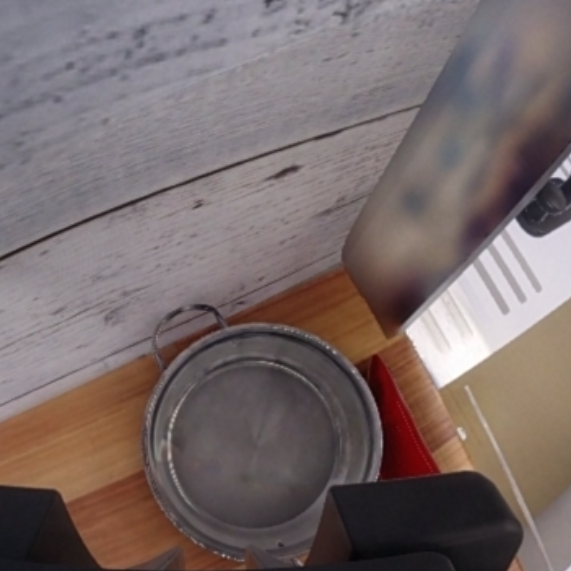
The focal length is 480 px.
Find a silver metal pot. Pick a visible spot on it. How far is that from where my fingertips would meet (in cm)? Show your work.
Where the fingertips would meet: at (215, 555), depth ≈ 14.6 cm
Silver metal pot: at (215, 409), depth ≈ 21.9 cm
Ahead = object depth - fingertip depth = 21.9 - 14.6 = 7.3 cm
Right of the fingertips ≈ -0.2 cm
Down from the fingertips ≈ -3.7 cm
Distance = √(ahead² + right² + down²) = √(7.3² + (-0.2)² + (-3.7)²) = 8.2 cm
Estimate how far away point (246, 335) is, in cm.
20.7
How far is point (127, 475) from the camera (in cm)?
20.7
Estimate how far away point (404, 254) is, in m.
0.198
